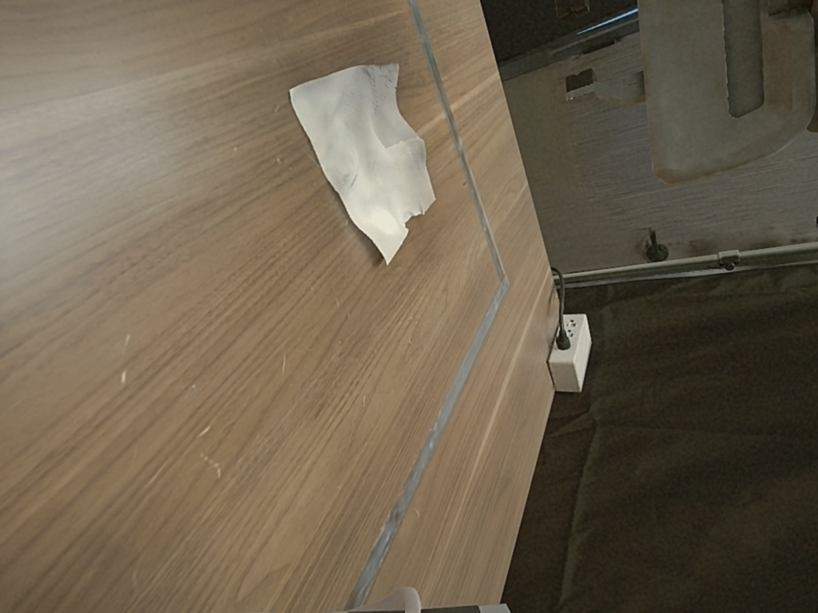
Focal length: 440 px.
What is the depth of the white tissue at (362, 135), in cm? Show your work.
Real size ≈ 14.5 cm
Edges: (340, 71), (400, 246)
Apparent size = √((400 - 340)² + (246 - 71)²) = 185 px
Distance from the camera = focal length × real size / apparent size = 440 × 14.5 / 185 = 34.5 cm
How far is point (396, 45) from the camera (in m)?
0.44
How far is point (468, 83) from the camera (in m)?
0.57
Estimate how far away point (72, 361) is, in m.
0.20
